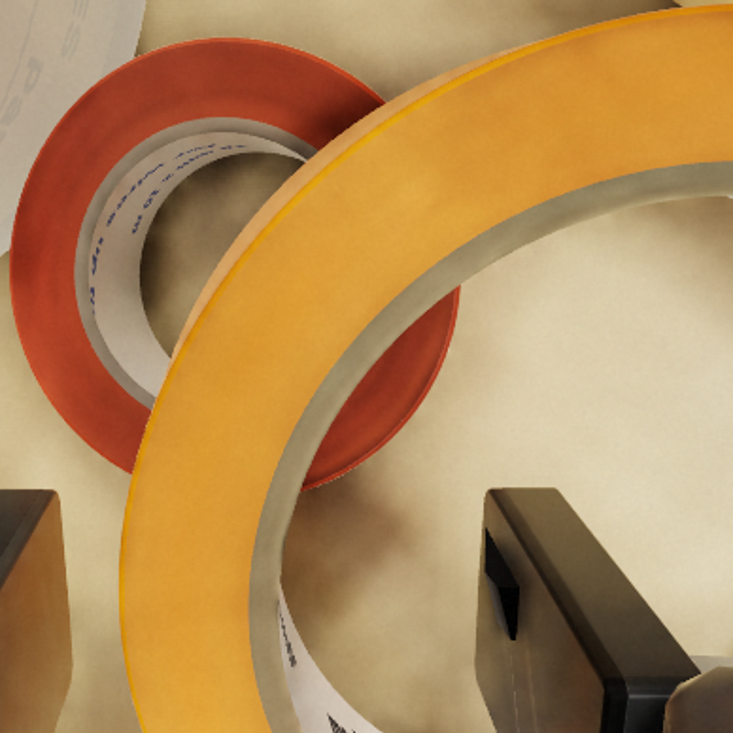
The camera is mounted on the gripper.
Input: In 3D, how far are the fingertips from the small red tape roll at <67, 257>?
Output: about 1.7 inches
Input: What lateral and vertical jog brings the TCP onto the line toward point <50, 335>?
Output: left: 1.0 inches, up: 0.8 inches
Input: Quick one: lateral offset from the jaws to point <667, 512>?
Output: right: 2.0 inches
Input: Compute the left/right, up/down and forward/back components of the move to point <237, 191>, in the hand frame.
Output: left: 0.1 inches, up: 1.4 inches, forward: 1.7 inches
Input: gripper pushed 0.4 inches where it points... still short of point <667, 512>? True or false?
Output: true
